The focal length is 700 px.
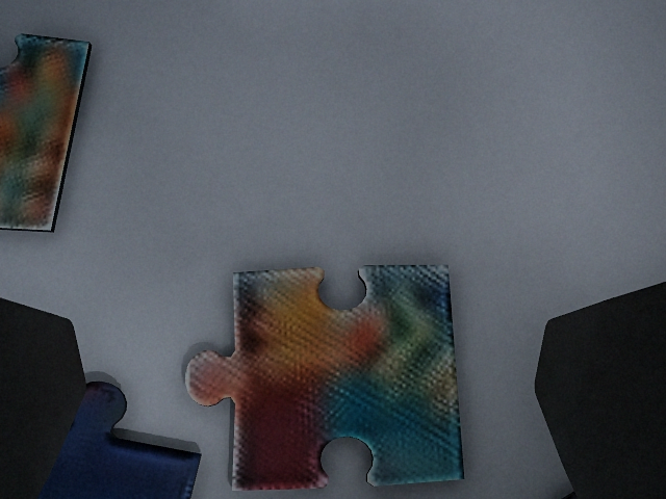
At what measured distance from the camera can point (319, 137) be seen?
0.533ft

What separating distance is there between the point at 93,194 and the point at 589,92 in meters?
0.118

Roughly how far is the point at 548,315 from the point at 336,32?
0.273ft

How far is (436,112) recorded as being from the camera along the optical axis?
165mm

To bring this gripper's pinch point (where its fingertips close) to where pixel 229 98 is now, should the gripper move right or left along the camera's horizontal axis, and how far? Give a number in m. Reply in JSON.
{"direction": "left", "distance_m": 0.021}

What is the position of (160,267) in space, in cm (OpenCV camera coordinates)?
(-3.8, 0.4, 15.3)

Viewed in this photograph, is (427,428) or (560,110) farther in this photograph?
(560,110)

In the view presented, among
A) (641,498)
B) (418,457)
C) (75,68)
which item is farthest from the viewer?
(75,68)

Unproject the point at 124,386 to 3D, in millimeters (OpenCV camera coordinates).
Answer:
(-44, 29, 146)

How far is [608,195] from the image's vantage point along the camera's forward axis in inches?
6.32

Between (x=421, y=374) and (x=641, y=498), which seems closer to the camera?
(x=641, y=498)

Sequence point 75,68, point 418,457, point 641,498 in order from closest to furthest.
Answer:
1. point 641,498
2. point 418,457
3. point 75,68

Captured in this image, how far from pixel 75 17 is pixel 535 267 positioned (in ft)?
0.407

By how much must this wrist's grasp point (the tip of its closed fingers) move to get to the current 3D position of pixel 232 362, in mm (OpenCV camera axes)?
(-18, 10, 54)

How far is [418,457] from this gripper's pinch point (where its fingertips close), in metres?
0.061

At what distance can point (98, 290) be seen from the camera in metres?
0.151

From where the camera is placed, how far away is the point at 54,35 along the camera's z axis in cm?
16.8

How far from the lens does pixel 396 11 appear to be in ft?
0.565

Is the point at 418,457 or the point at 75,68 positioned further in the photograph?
the point at 75,68

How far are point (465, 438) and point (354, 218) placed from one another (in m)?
0.053

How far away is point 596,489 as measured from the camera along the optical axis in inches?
2.90

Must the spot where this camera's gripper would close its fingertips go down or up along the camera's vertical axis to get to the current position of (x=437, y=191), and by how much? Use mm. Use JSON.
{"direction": "up", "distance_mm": 26}

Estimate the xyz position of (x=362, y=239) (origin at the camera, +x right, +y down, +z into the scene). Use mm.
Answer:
(7, -2, 156)

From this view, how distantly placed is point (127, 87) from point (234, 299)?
0.191 feet

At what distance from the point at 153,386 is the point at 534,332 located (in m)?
0.082

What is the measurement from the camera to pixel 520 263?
0.156m

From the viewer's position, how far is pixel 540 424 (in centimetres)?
14.6
